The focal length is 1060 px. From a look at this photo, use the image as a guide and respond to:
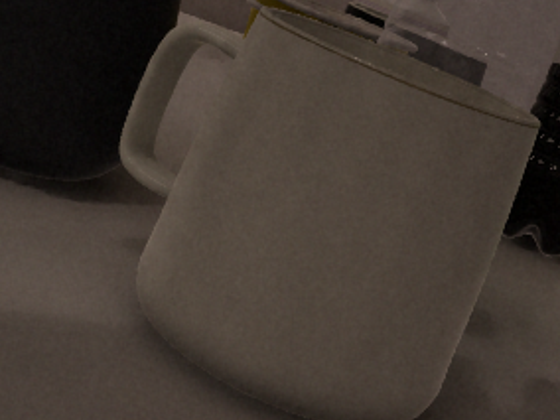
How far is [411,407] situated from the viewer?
0.934ft

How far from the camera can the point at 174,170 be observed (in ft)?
1.504

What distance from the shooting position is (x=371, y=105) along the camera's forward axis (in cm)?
25.5

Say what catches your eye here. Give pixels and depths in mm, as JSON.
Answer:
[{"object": "white mug", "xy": [316, 241], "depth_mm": 260}, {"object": "dark grey mug", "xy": [40, 58], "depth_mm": 343}]

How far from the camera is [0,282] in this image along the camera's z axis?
0.909 feet

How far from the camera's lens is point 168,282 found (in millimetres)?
280

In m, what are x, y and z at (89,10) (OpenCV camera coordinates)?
(-0.063, -0.066, 0.344)

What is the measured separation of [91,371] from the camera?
25.1cm

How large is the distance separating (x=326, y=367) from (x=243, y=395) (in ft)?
0.076

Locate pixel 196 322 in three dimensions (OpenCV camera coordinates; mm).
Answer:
(-22, 29, 272)

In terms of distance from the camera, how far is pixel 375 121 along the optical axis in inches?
10.04

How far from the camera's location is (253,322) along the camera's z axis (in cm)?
26.6

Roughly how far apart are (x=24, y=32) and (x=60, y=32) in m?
0.012

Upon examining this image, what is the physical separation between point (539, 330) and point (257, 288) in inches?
8.62
